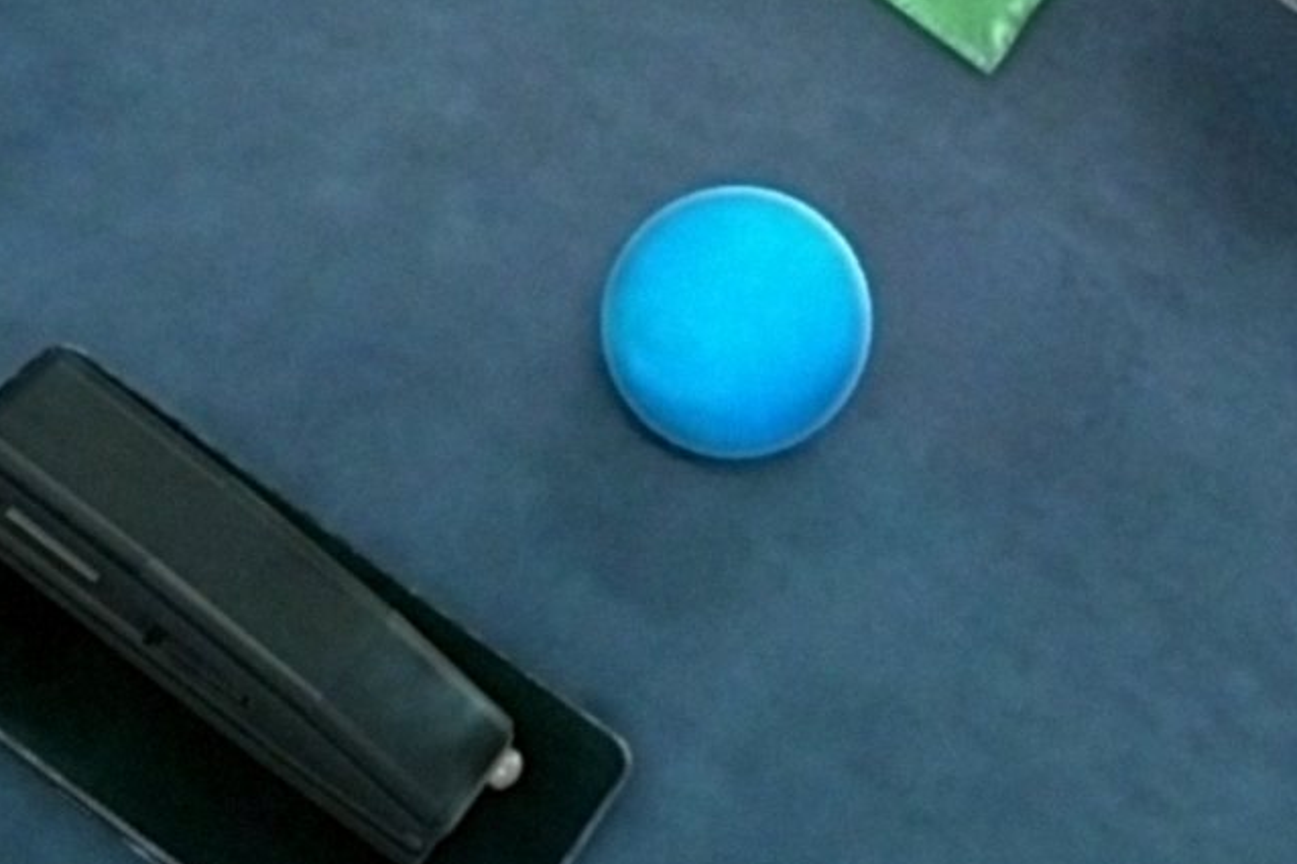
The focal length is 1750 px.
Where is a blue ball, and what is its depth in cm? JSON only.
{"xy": [732, 299], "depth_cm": 38.3}
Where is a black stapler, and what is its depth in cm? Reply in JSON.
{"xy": [232, 574], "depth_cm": 31.5}
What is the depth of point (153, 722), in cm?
35.1
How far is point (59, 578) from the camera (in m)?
0.345
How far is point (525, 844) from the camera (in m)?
0.358
